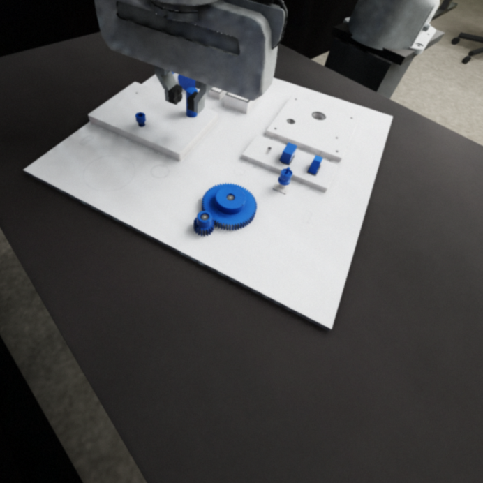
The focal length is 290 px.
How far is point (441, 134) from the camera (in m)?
0.47
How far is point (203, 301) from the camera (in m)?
0.28
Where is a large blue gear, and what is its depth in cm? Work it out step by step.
Position in the image: (220, 209)
Opposite edges: (202, 200), (255, 213)
Size in pixels = √((255 − 202)² + (213 − 200)²) = 55 px
True size ≈ 6.1 cm
Depth = focal length × true size ÷ size in pixels = 290 × 6.1 ÷ 55 = 32.2 cm
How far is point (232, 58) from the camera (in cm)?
28.1
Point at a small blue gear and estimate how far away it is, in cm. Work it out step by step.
Position in the image: (209, 225)
Opposite edges: (203, 210), (203, 236)
Size in pixels = 236 − 210 = 26 px
True size ≈ 2.8 cm
Depth = focal length × true size ÷ size in pixels = 290 × 2.8 ÷ 26 = 31.2 cm
